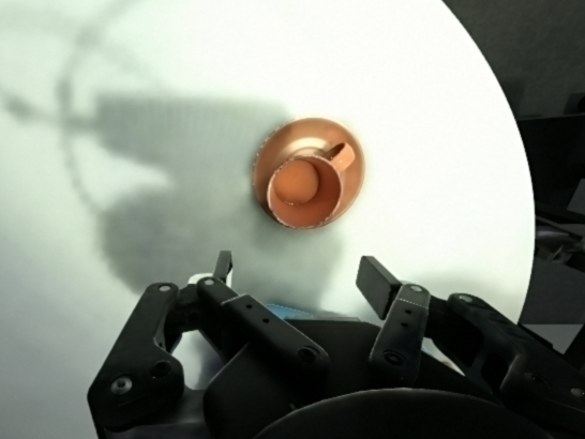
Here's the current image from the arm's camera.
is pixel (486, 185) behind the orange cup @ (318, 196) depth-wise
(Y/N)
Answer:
Y.
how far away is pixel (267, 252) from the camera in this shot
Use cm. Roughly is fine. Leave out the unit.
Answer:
28
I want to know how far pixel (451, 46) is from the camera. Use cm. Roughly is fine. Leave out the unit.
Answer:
24
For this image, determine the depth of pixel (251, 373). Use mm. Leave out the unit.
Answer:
69
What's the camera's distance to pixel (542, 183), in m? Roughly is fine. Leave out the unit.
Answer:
1.33
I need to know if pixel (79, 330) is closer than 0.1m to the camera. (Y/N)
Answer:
N.
